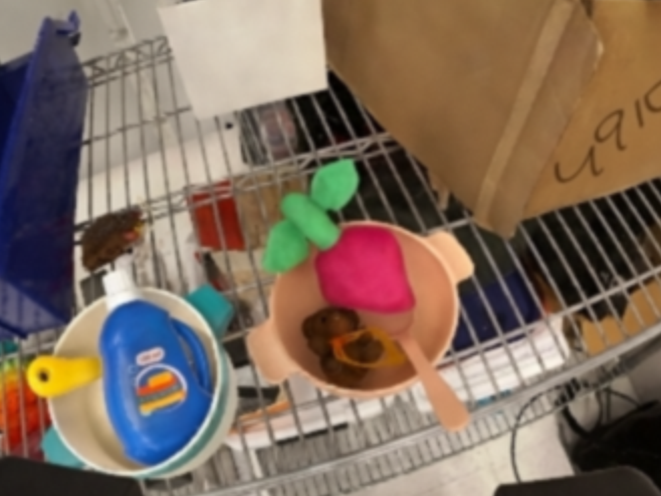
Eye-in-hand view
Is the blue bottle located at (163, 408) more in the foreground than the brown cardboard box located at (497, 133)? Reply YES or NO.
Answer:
YES
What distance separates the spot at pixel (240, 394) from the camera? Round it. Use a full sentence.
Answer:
From the lens, the spot at pixel (240, 394) is about 68 cm away.
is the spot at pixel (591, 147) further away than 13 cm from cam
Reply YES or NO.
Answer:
YES
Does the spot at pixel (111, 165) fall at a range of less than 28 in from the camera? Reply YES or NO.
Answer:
NO
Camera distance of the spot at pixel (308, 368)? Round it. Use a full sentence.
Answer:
The spot at pixel (308, 368) is at a depth of 32 cm.
